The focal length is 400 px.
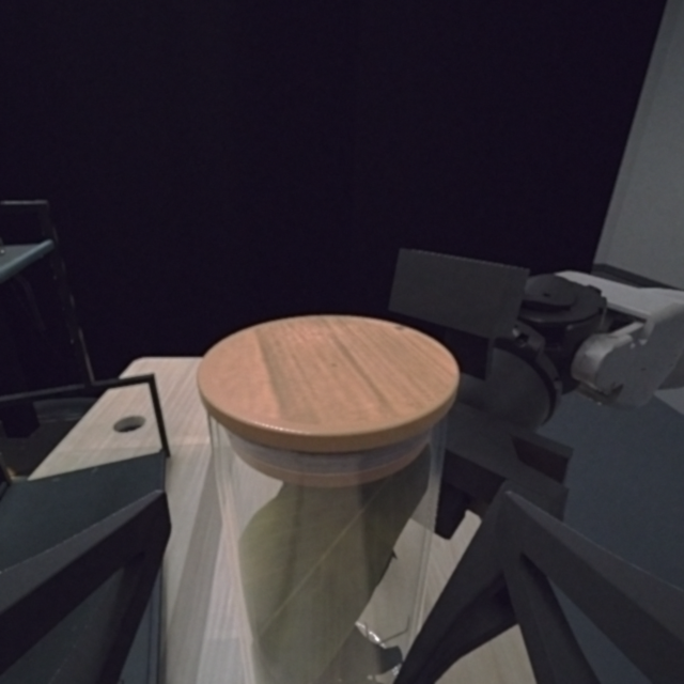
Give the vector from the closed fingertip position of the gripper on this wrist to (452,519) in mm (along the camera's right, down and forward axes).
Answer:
(53, 36, 75)

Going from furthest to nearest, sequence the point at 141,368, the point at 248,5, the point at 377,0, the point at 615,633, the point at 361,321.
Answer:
the point at 377,0, the point at 248,5, the point at 141,368, the point at 361,321, the point at 615,633

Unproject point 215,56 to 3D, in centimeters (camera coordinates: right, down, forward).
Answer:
(-39.8, -89.9, 127.3)

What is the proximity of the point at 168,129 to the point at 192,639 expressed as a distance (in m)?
1.433

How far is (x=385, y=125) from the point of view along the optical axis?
1516 mm

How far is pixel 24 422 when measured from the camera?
1585mm

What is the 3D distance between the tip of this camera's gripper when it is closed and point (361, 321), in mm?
59

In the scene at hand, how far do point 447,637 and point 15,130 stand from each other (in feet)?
5.986

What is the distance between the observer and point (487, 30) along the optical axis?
1.427m

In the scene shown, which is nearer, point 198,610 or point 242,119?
point 198,610

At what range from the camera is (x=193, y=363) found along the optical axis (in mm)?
880

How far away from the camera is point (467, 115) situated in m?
1.530

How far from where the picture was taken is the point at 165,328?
63.32 inches

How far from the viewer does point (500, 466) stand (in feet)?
0.506

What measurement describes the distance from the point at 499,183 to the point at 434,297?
172.9cm

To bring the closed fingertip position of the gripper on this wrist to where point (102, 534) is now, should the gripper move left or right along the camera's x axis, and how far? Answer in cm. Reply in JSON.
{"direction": "left", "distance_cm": 4.6}

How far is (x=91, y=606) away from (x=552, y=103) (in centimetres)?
193.8

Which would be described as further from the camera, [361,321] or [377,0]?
[377,0]

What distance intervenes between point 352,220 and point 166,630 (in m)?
1.489

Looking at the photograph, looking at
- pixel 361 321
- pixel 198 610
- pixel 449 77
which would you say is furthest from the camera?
pixel 449 77

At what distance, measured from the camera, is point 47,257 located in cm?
150.6

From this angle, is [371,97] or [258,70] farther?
[371,97]

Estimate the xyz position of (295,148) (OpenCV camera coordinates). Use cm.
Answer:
(-16.7, -69.6, 145.2)

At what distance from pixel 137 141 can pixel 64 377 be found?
3.373ft

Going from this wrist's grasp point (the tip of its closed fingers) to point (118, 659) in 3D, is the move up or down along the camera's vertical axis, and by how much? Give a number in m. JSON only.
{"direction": "down", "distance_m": 0.023}

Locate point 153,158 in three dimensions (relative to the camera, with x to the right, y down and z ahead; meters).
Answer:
(-0.634, -0.616, 1.361)

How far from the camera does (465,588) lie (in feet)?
0.426
